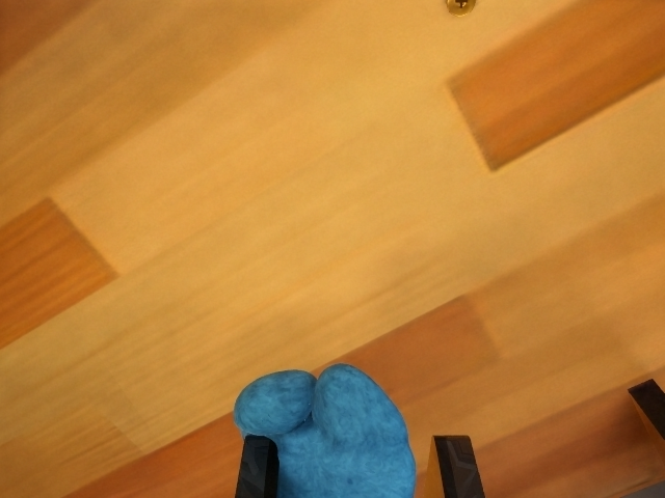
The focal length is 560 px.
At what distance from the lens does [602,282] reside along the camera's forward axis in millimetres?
170

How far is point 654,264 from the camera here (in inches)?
6.58

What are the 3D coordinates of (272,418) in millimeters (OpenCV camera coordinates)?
(-10, 29, 96)

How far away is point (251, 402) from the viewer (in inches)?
3.81

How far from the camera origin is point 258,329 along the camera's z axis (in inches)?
6.93

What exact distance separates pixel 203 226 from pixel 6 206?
0.055 meters

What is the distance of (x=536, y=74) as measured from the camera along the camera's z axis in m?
0.143

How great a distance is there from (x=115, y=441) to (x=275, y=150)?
0.121 meters

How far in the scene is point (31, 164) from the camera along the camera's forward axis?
15.2 centimetres

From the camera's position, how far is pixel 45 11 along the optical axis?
0.135m

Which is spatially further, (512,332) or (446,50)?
(512,332)

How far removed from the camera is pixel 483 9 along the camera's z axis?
13.6 centimetres

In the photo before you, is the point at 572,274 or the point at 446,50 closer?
the point at 446,50

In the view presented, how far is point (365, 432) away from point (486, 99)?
9.5cm

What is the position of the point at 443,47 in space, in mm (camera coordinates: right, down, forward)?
(28, -51, 140)

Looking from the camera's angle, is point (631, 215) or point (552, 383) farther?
point (552, 383)

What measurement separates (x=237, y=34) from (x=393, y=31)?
0.039 metres
